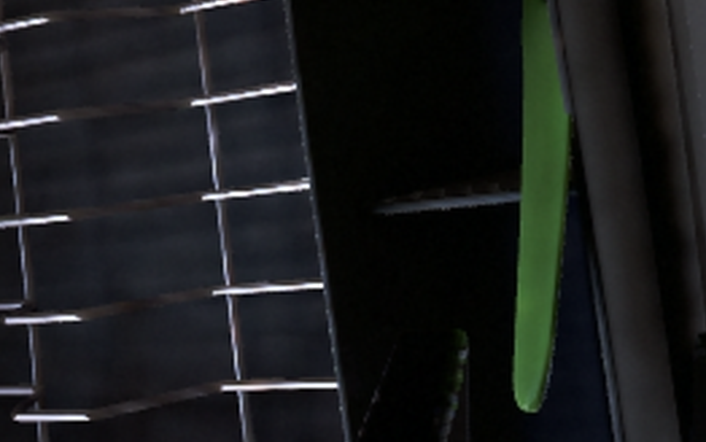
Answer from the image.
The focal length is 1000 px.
Prompt: What depth does the camera see the grey dish drying rack at x=33, y=168 at, in m? Roughly is fine.
Response: About 0.42 m from the camera.

Prompt: Please tell me the depth of the green knife at x=532, y=300 as seen from the camera. Report lengths in m. Roughly is fine.
Response: It's 0.14 m away.

Prompt: which one is more distant the spot at pixel x=650, y=163 or the spot at pixel x=111, y=343
Response: The spot at pixel x=111, y=343 is further.

